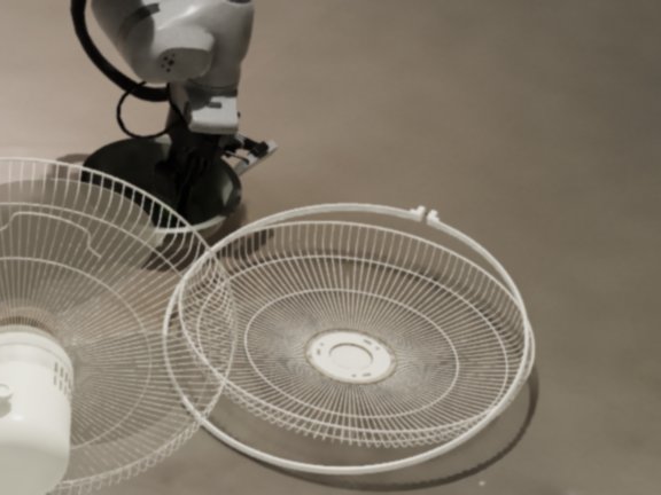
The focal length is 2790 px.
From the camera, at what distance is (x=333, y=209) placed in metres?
3.725

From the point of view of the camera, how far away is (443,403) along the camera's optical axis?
353.3 centimetres

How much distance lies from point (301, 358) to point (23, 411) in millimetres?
854

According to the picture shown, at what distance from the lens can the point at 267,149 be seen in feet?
12.107

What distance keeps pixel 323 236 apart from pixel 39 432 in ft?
3.458

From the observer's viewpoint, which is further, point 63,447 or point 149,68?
point 149,68

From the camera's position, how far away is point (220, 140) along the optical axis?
368.4cm

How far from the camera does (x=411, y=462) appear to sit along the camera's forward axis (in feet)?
11.159

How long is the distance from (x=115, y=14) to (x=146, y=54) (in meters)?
0.083

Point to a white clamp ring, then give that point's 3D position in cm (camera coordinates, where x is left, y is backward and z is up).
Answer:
(445,228), at (-15.3, -369.2, 2.5)

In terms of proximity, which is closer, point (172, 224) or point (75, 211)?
point (75, 211)

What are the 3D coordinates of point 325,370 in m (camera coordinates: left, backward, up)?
(0.007, -3.568, -0.158)

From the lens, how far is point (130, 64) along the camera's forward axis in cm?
357.7

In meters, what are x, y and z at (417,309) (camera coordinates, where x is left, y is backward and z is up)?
(-0.115, -3.703, -0.083)

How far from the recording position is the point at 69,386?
286.1 cm

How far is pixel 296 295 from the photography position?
369.2cm

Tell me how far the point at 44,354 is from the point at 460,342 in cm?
92.7

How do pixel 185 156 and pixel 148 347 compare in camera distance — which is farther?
pixel 185 156
